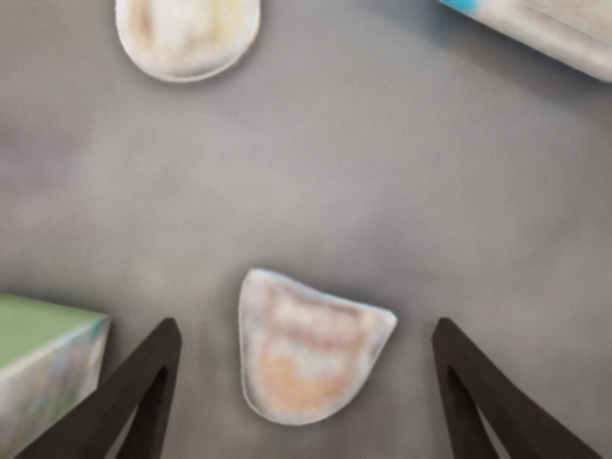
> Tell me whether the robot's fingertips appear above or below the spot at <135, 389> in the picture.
Above.
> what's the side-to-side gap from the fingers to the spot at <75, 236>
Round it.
Left: 10cm.
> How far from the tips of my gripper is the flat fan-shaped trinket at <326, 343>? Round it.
3cm.
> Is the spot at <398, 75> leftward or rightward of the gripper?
Right.
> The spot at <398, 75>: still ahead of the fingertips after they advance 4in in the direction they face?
Nope.
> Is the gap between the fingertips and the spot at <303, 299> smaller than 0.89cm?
Nope.
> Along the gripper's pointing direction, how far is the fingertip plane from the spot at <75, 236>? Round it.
4cm.
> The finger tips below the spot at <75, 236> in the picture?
Yep.
